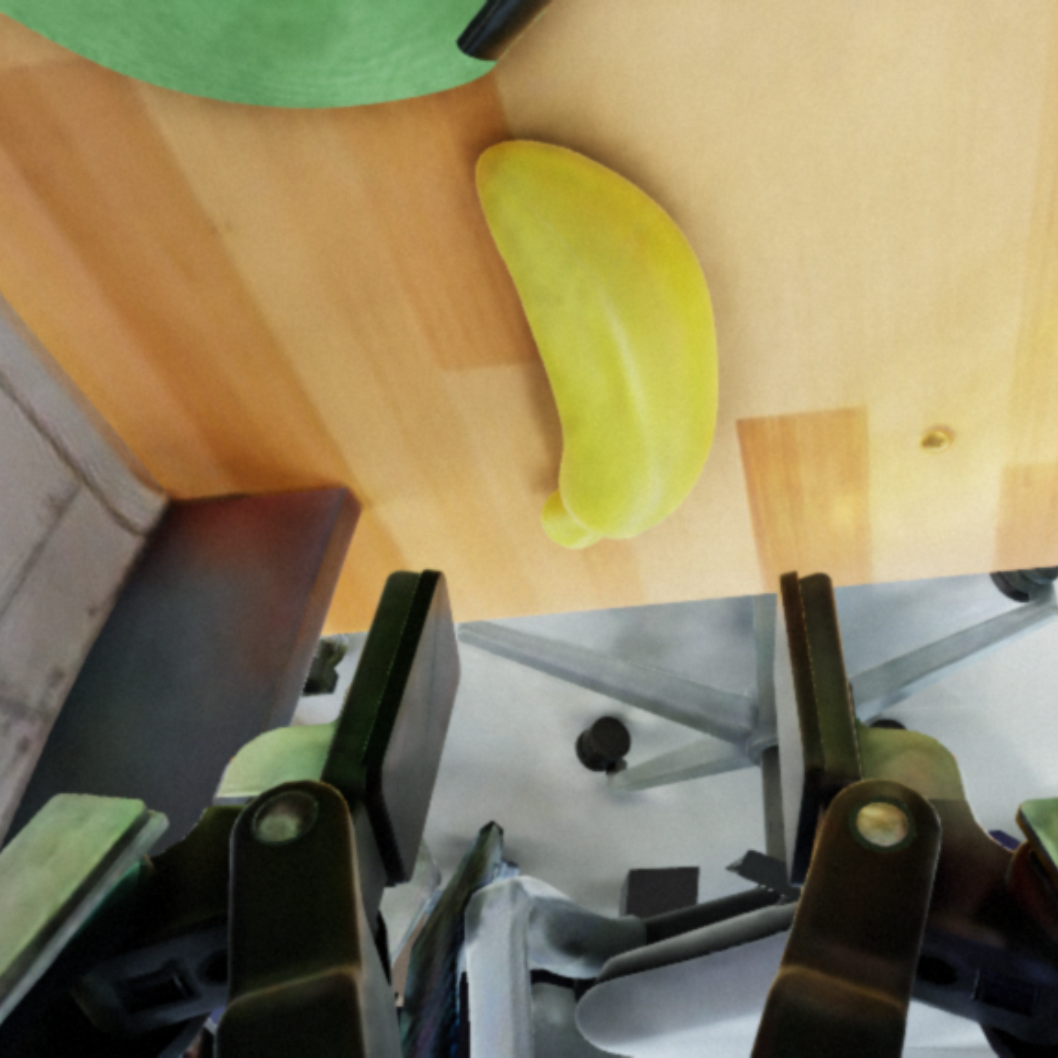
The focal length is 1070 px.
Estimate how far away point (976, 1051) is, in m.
0.895
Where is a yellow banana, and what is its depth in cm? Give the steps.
Position in the image: (649, 441)
Endpoints: (576, 152), (648, 528)
Apparent span = √((648 − 576)² + (528 − 152)²) = 383 px
True span ≈ 7.3 cm
Distance = focal length × true span / apparent span = 1070 × 7.3 / 383 = 20.4 cm
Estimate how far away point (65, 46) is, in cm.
17.1
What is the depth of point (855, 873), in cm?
10.5
